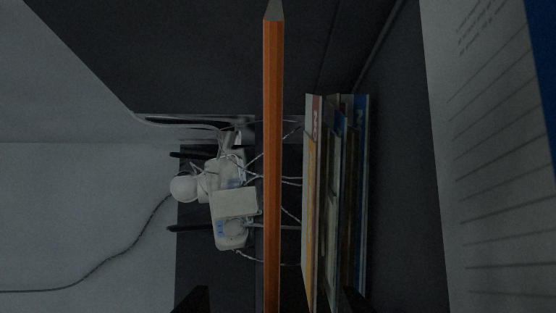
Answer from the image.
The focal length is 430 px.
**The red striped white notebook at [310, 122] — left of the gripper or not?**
No.

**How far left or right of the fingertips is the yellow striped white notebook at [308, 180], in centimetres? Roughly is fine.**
right 4

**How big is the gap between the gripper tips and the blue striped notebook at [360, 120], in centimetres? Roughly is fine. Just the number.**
40

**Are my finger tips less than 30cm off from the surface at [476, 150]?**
Yes.

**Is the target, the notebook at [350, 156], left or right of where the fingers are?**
right

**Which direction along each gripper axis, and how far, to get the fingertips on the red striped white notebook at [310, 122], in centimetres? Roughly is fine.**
right 4, down 11, forward 42

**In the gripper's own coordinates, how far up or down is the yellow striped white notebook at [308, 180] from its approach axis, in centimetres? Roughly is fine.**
down 17

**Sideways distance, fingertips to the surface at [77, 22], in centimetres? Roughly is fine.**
left 21

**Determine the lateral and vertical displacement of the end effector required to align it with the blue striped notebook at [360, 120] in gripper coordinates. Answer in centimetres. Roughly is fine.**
right 10, down 9

